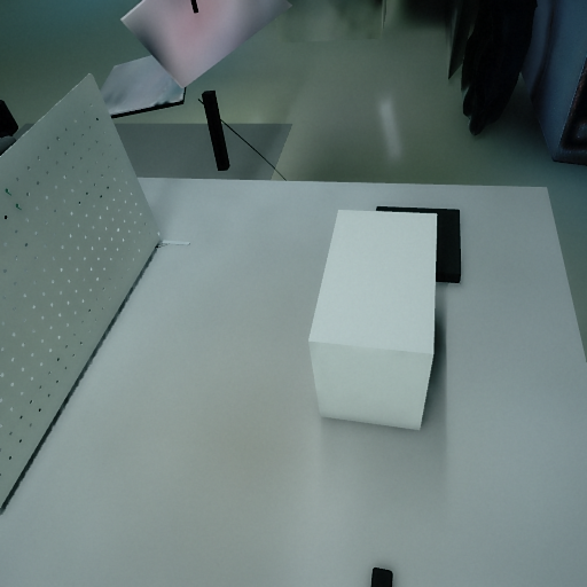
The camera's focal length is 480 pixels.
Between the white pegboard at pixel x=28, y=145 and the surface at x=153, y=224, the one closer to the camera is the white pegboard at pixel x=28, y=145.
Straight-line distance, the surface at x=153, y=224 to the surface at x=73, y=95: 0.314 m.
From where the picture was taken, the surface at x=329, y=377 is about 0.649 m away.
Comparing the surface at x=404, y=337 with the surface at x=54, y=178, the object at greater depth is the surface at x=54, y=178.
